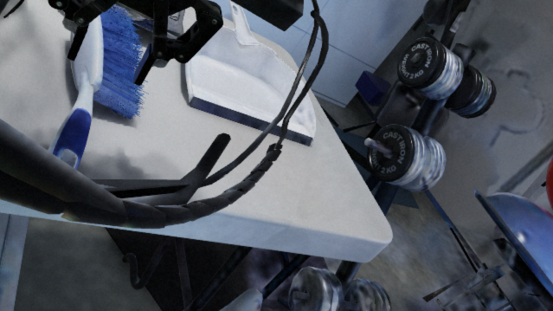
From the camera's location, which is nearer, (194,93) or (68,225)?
(194,93)

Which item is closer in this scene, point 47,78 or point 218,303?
point 47,78

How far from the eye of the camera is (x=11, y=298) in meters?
0.547

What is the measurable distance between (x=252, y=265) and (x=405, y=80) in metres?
0.984

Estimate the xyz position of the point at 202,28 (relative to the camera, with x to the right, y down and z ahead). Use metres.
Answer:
(-0.066, -0.113, 0.368)

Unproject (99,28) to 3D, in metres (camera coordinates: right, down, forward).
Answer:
(-0.200, -0.144, 0.470)

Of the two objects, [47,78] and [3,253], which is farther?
[3,253]

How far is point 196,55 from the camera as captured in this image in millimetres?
708

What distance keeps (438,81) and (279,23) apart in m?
0.818

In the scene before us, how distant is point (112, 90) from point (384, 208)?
0.889 metres

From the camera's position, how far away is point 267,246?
0.533 metres

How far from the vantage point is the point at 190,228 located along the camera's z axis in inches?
18.32

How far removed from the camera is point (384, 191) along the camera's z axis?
3.814ft

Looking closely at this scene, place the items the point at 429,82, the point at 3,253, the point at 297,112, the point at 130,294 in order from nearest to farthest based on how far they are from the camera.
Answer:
1. the point at 3,253
2. the point at 297,112
3. the point at 429,82
4. the point at 130,294

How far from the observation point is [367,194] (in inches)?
27.54

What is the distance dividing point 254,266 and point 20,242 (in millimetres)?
1146

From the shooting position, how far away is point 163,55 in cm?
38.1

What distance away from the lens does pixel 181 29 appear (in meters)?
0.708

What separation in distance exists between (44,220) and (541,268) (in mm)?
1671

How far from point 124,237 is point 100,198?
1444mm

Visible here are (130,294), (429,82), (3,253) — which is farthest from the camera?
(130,294)

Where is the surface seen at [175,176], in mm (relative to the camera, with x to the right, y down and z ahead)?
(-111, 23, 461)

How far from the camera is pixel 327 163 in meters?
0.701
